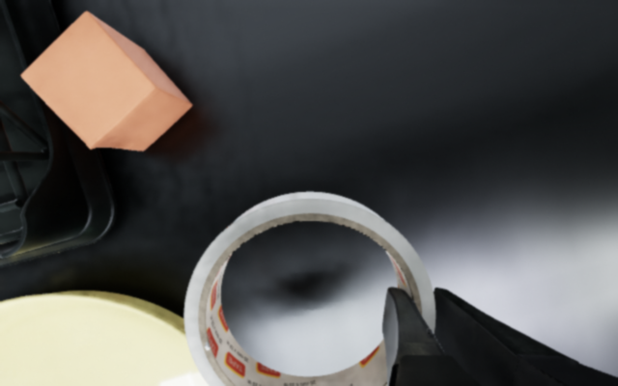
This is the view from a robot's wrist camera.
From the lens, the spot at pixel (53, 219) is about 4.4 inches away.
Measured from the camera, the black dish rack seen at (11, 156) is 4.1 inches away.
distance from the black dish rack seen at (11, 156) to the spot at pixel (377, 362) is roughly 6.4 inches
Depth-wise, of the orange cube seen at (112, 74) and the spot at pixel (22, 102), the nearer is the orange cube seen at (112, 74).
Between the white tape roll seen at (222, 362) and the spot at pixel (353, 335), the one that comes first in depth is the white tape roll seen at (222, 362).
In the real scene, the orange cube seen at (112, 74) and the white tape roll seen at (222, 362) are separated by 4.5 inches, point to point.
The image puts the spot at pixel (71, 204) at a depth of 4.7 inches.
In camera coordinates, the spot at pixel (182, 199) has a depth of 5.6 inches.
